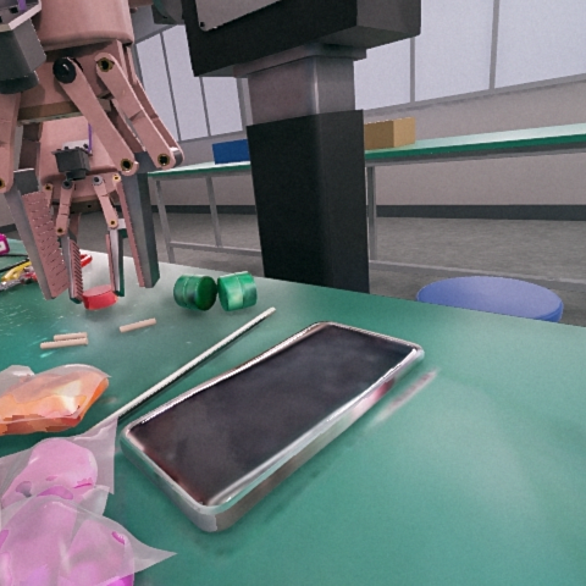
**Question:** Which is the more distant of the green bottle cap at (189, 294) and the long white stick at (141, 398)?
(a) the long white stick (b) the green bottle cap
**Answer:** b

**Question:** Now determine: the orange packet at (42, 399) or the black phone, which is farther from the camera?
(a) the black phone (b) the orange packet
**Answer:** b

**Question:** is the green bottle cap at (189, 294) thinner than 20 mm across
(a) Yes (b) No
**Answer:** b

